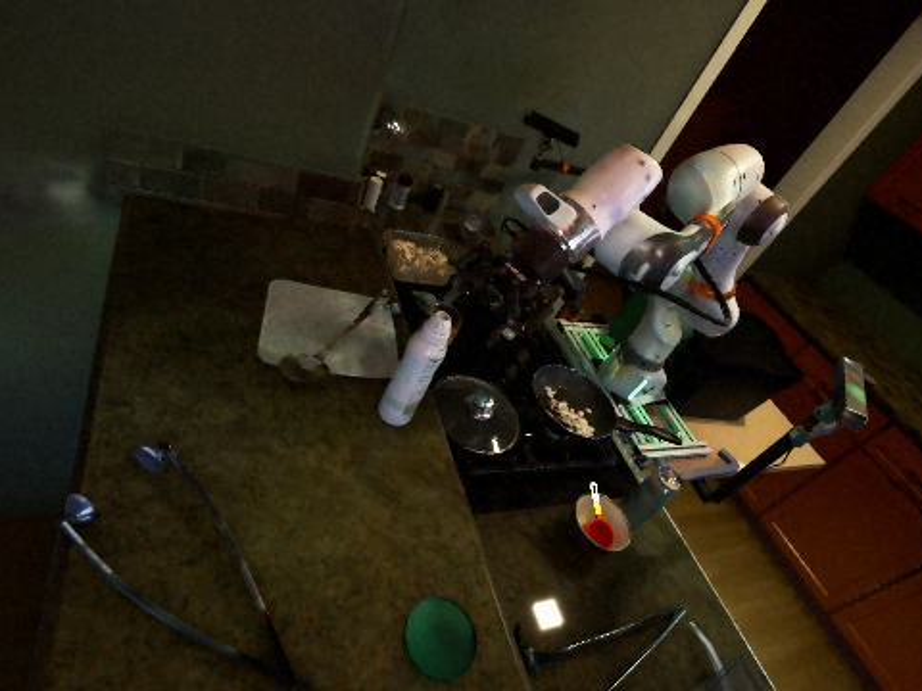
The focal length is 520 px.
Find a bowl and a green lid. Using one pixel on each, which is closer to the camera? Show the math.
Bowl: pixel (617, 526), depth ≈ 97.1 cm
Green lid: pixel (440, 645), depth ≈ 57.8 cm
Comparison: 57.8 < 97.1
Answer: green lid
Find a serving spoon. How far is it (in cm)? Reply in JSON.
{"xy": [304, 375], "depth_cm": 76.5}
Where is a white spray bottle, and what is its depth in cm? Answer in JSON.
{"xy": [425, 354], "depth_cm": 67.9}
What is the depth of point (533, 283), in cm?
70.8
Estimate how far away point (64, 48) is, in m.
0.75
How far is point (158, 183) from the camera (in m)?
0.91
